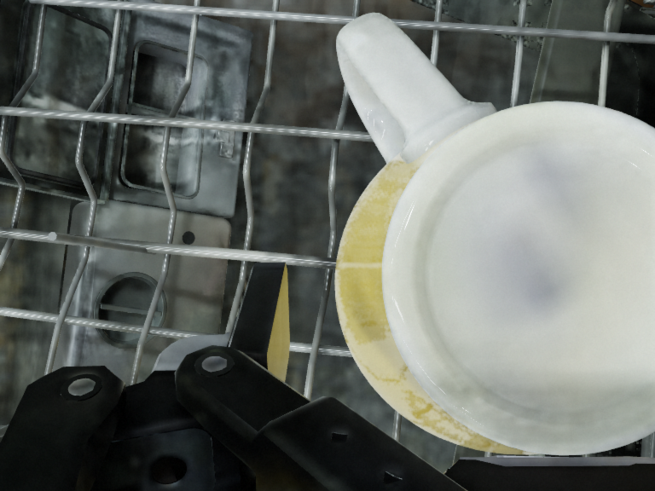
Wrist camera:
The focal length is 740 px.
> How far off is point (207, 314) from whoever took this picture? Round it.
0.38 m
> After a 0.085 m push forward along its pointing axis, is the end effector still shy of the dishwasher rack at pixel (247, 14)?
Yes
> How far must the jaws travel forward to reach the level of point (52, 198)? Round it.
0.15 m
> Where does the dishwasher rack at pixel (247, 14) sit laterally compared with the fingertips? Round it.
Left by 0.07 m
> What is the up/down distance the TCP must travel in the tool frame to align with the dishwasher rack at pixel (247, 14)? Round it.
Up by 0.04 m
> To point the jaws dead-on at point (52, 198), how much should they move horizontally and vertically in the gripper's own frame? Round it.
Left by 0.16 m, down by 0.04 m
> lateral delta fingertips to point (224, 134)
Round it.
Left by 0.09 m
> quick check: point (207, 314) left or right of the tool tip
Left
